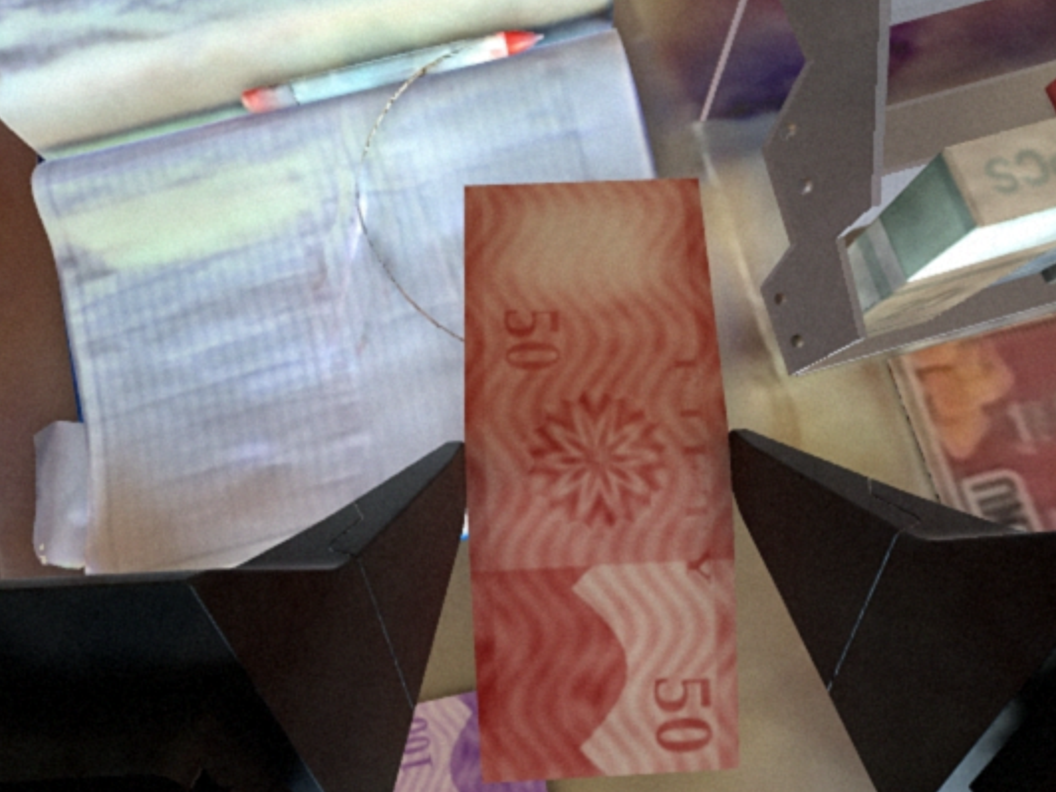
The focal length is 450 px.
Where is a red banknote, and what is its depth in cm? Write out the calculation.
Position in the image: (574, 497)
Endpoints: (581, 182), (614, 775)
Span in the image = sqrt((614 - 581)^2 + (775 - 182)^2) = 594 px
Real span ≈ 15.6 cm
Depth = focal length * real span / span in the image = 450 * 15.6 / 594 = 11.8 cm
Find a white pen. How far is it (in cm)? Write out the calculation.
Position in the image: (312, 92)
Endpoints: (242, 103), (543, 35)
Span in the image = sqrt((543 - 242)^2 + (103 - 35)^2) = 309 px
Real span ≈ 13.5 cm
Depth = focal length * real span / span in the image = 450 * 13.5 / 309 = 19.7 cm
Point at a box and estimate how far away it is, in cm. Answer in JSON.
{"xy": [912, 245], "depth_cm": 13.0}
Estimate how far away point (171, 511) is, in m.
0.18
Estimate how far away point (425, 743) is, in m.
0.18
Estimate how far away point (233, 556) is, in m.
0.18
